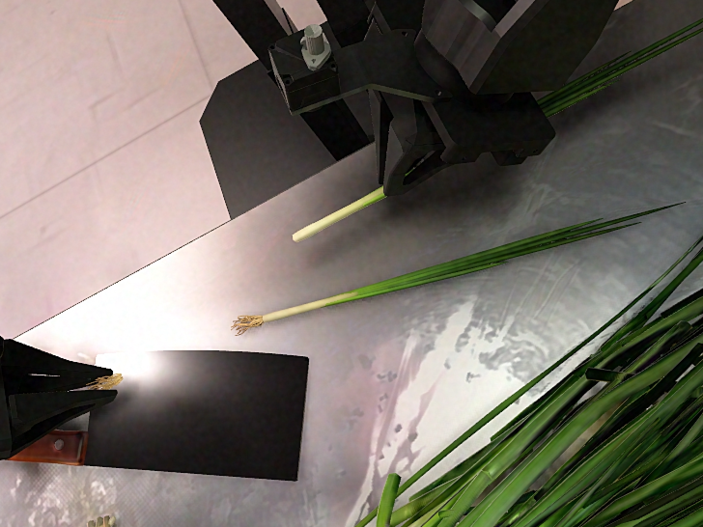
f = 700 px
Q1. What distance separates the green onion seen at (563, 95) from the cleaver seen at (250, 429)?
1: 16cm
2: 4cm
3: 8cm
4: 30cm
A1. 4

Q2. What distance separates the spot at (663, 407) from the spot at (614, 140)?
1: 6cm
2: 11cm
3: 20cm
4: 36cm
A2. 3

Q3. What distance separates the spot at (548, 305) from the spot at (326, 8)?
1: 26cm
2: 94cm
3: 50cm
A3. 3

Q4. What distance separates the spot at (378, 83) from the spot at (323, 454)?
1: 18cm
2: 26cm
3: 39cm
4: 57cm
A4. 2

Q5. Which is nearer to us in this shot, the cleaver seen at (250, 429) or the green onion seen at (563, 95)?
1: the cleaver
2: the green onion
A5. 2

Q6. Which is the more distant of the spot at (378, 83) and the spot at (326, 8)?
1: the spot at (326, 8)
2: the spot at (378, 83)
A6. 1

